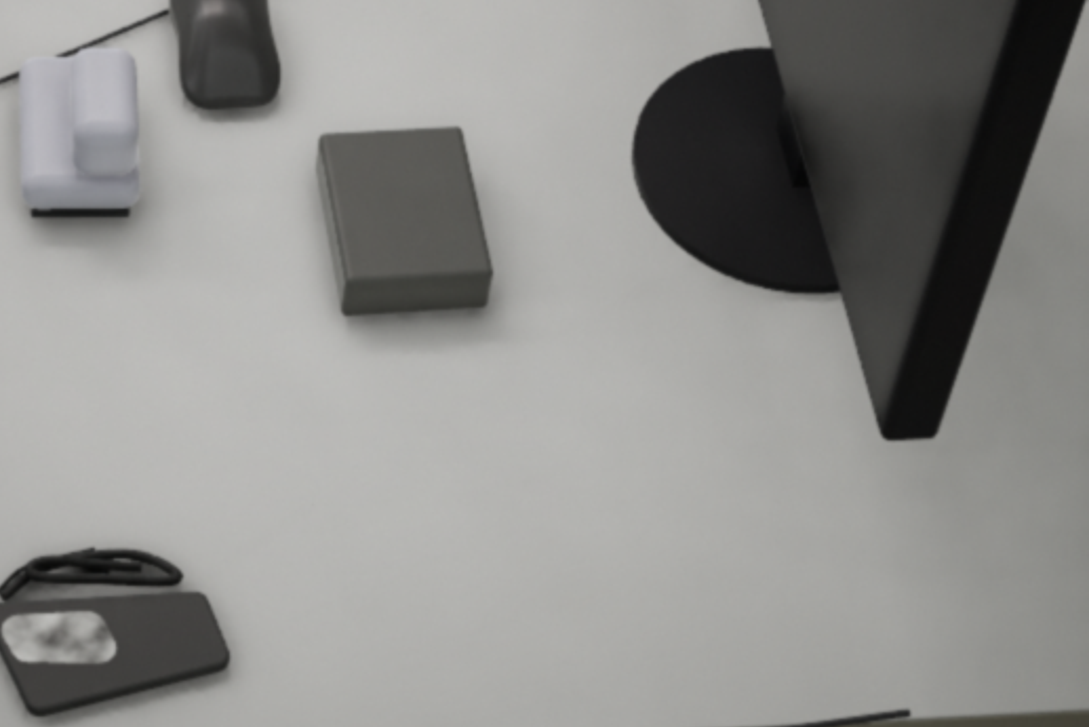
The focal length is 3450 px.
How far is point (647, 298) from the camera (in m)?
2.102
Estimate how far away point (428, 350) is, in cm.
205.8
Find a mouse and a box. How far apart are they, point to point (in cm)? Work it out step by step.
Mouse: pixel (243, 72), depth ≈ 216.5 cm
Box: pixel (418, 188), depth ≈ 209.7 cm
Difference across the image ≈ 13.1 cm
Depth difference = 216.5 - 209.7 = 6.8 cm
Straight-line distance = √(difference across the image² + depth difference²) = √(13.1² + 6.8²) = 14.8 cm
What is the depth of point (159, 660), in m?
1.884
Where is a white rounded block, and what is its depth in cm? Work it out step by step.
Position in the image: (60, 93)
Opposite edges: (77, 52), (82, 216)
Size in the image = √((82 - 77)² + (216 - 52)²) = 164 px
Real size ≈ 10.0 cm
Depth = focal length · real size / size in the image = 3450 · 10.0 / 164 = 210.4 cm
